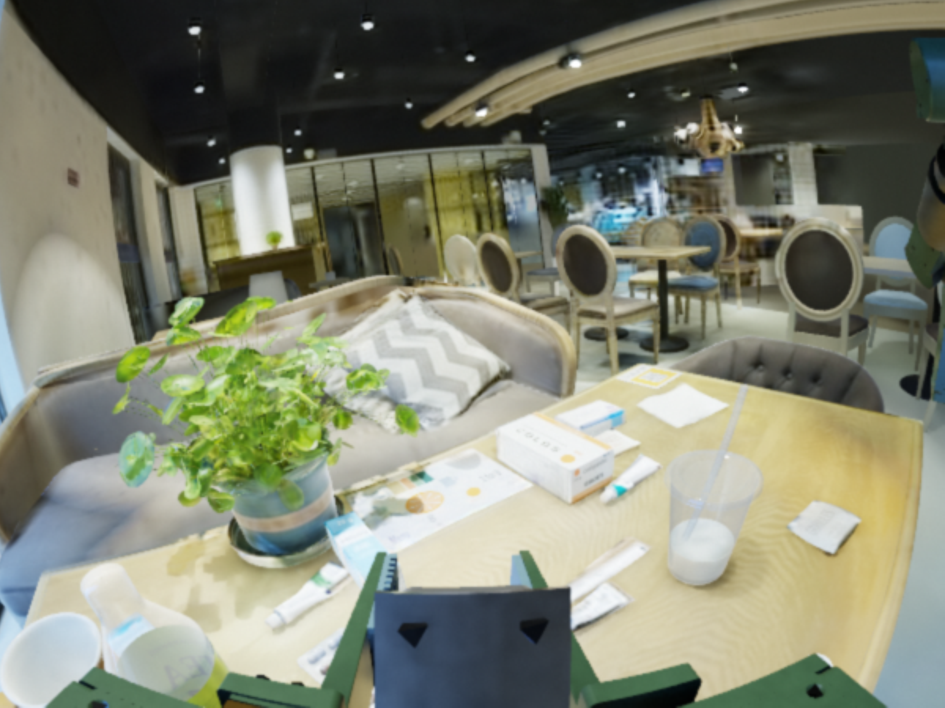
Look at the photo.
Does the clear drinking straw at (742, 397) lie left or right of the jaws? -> right
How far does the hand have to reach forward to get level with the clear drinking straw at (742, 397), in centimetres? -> 15.0 cm
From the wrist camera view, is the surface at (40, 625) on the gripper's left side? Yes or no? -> yes
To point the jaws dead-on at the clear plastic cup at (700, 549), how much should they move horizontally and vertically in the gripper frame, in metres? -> 0.217 m right; 0.094 m down
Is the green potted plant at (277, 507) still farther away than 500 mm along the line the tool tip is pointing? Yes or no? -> no
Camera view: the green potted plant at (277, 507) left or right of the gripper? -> left
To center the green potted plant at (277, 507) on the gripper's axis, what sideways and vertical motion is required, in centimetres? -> 17.9 cm left; 9.4 cm down
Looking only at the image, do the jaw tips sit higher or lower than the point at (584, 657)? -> higher
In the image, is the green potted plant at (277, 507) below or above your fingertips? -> above
